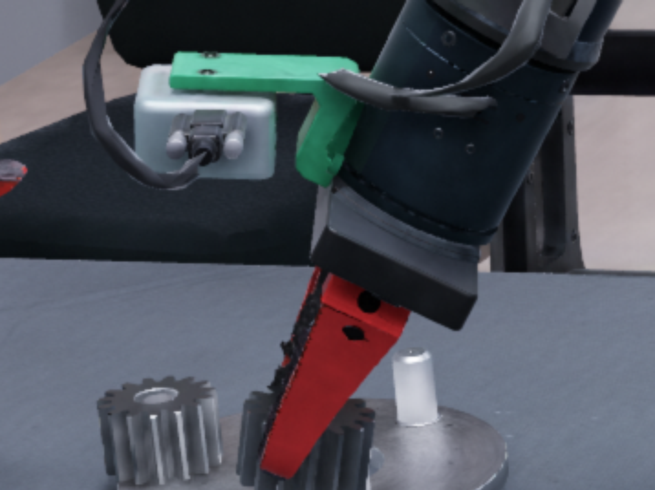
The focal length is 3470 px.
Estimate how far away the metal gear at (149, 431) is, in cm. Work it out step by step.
Real size ≈ 4.2 cm
Edges: (100, 438), (219, 423)
Apparent size = √((219 − 100)² + (438 − 423)²) = 120 px
Distance from the camera = focal length × real size ÷ apparent size = 3470 × 4.2 ÷ 120 = 121.5 cm
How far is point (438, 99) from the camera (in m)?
1.03
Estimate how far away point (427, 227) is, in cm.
105.3
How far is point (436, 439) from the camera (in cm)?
123.3
